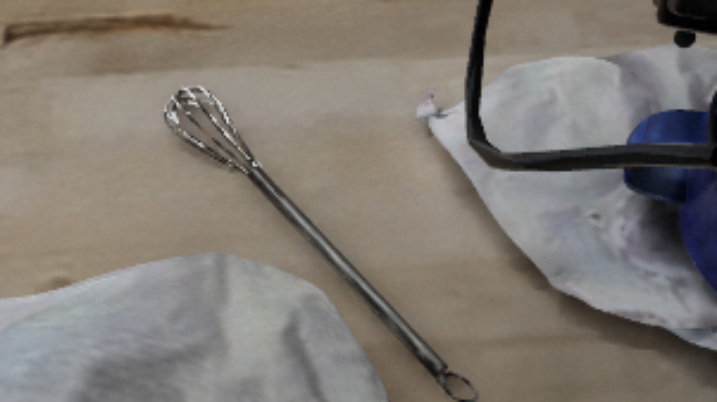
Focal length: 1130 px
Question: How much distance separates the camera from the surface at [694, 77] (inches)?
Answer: 18.3

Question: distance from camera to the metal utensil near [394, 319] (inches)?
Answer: 15.7

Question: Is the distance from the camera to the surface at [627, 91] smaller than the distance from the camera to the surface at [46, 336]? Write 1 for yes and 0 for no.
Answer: 0

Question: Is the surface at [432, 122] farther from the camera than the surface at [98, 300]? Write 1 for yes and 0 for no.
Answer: 1

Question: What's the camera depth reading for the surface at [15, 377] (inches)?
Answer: 11.4

